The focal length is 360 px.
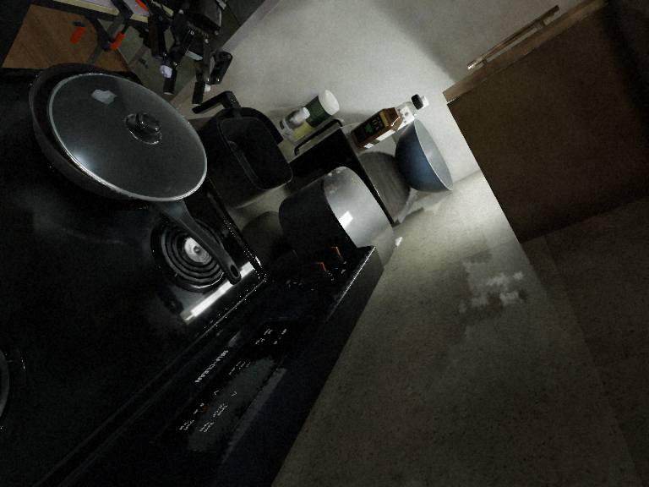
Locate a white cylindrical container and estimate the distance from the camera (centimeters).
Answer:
(290, 123), 112.2 centimeters

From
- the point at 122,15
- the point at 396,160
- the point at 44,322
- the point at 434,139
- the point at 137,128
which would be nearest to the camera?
the point at 44,322

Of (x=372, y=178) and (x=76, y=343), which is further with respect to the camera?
(x=372, y=178)

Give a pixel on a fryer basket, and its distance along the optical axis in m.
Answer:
[259, 158], 1.073 m

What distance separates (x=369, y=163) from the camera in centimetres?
112.3

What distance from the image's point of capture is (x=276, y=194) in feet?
3.81

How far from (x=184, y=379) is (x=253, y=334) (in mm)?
141

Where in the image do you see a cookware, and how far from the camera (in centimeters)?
[115,140], 59.0 centimeters

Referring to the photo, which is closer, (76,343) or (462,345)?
(462,345)

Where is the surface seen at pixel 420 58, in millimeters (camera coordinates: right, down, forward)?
(358, -689, 1353)

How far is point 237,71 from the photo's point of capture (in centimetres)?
164.7

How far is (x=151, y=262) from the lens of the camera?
666 millimetres

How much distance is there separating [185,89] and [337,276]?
5.087ft

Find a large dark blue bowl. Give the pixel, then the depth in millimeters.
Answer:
(414, 165), 1234 millimeters

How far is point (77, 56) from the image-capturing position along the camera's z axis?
5.949 ft

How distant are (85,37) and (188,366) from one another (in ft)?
6.82

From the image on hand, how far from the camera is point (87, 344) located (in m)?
0.53

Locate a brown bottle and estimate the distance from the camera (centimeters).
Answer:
(371,127), 104.7 centimeters

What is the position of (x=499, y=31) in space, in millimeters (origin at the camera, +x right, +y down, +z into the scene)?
(594, -721, 1234)

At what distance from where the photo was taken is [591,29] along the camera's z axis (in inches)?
19.71

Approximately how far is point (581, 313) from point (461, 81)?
390 millimetres

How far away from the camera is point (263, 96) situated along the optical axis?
5.399 feet
